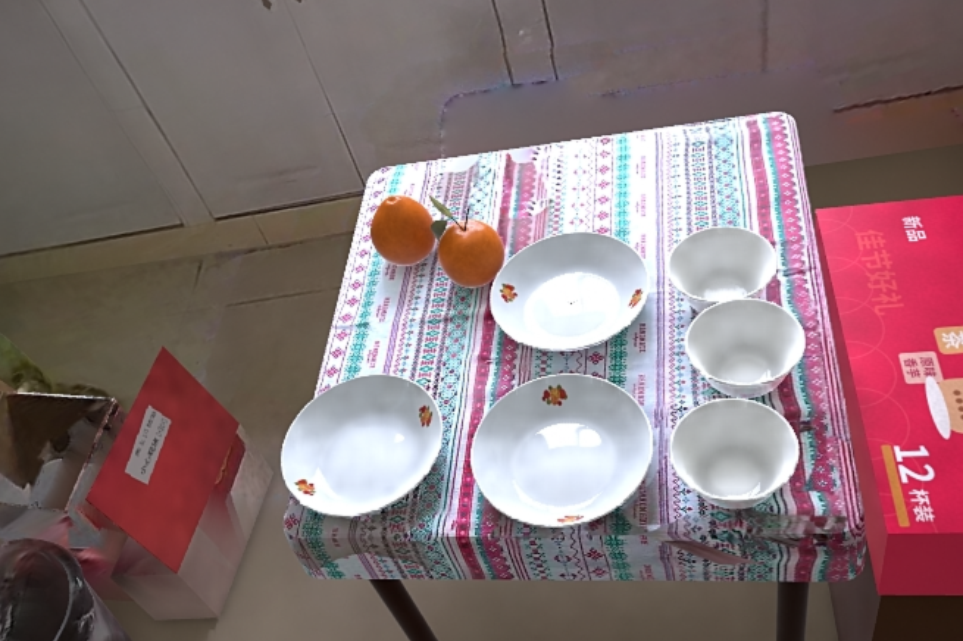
(1) For the log: distance between the red box near 168,506 and the white round plate near 597,428 in cm? Digits only.
Solution: 79.5
(2) To pick up the white bowl near 731,446, how wide is it across in cm? Digits only.
Solution: 10.9
(3) For a 10 centimetres opening, is the large white plate near 337,446 narrow enough?
Solution: no
